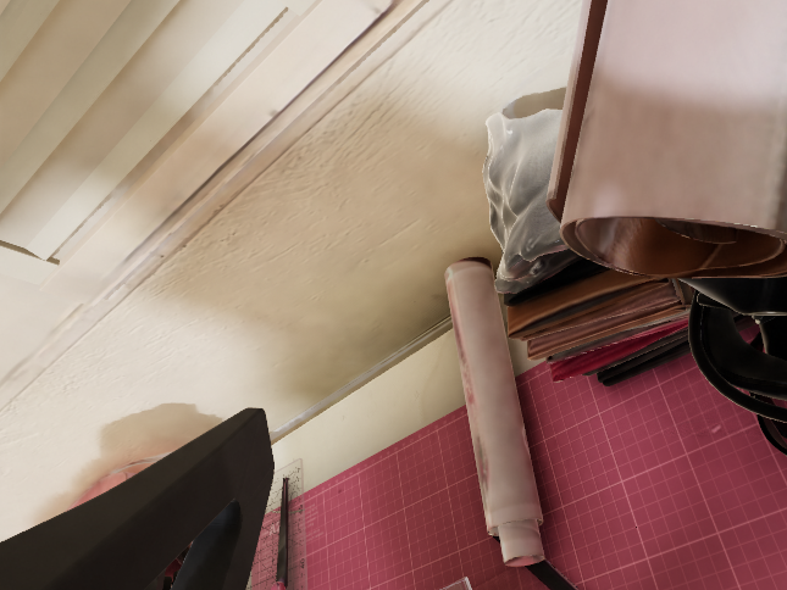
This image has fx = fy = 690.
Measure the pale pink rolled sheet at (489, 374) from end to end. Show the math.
True span ≈ 24.5 cm
Edges: (469, 257), (522, 565)
Apparent span = √((522 − 469)² + (565 − 257)²) = 313 px
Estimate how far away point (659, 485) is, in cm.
45.3
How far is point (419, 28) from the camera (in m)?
0.432
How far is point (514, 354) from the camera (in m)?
0.574
